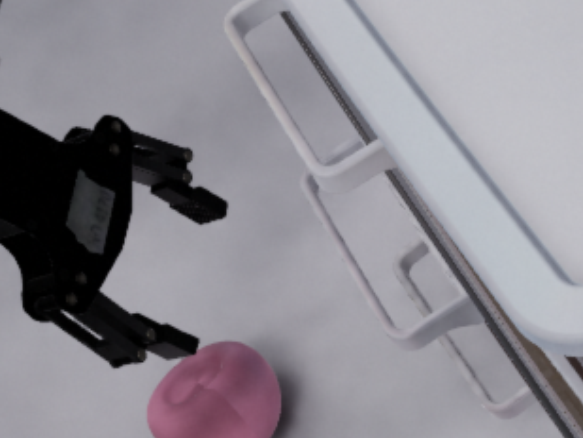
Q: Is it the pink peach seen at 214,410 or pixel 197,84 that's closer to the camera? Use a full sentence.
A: Depth-wise, of the pink peach seen at 214,410 and pixel 197,84, the nearer is the pink peach seen at 214,410.
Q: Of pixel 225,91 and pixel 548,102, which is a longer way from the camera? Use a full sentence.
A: Seen from the camera, of pixel 225,91 and pixel 548,102 the further one is pixel 225,91.
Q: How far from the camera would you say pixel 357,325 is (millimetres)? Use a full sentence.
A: The scene depth at pixel 357,325 is 778mm.
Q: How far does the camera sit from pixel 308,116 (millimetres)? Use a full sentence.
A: The distance from the camera to pixel 308,116 is 863mm.
